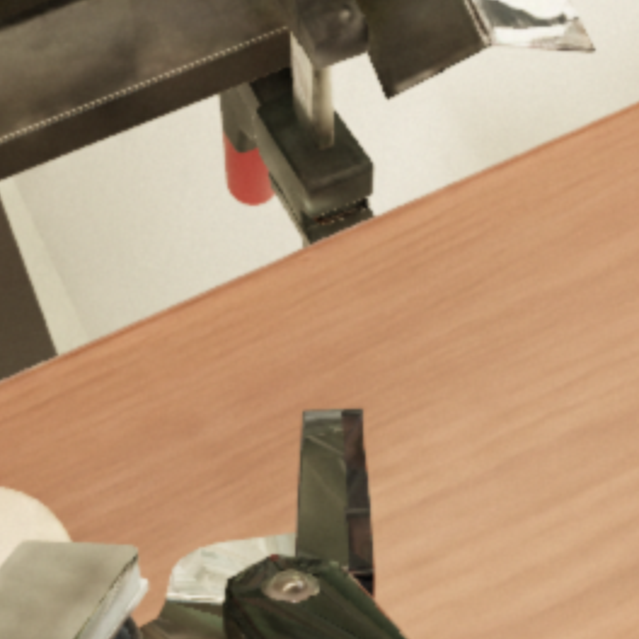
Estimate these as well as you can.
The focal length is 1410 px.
Is it the case that the surface at x=131, y=572 lies farther from the camera than the surface at x=577, y=25?
no
need distance the surface at x=352, y=507 to the surface at x=424, y=64
Reply in plain English.
Just about 24.5 cm.
How much is the distance from the surface at x=577, y=25 to the surface at x=315, y=494? Reply in plain English.
About 26.7 cm, straight-line.
From the camera's point of view, which is nearer: the surface at x=344, y=606 or the surface at x=315, y=494? Reply in plain English.
I'd say the surface at x=344, y=606.
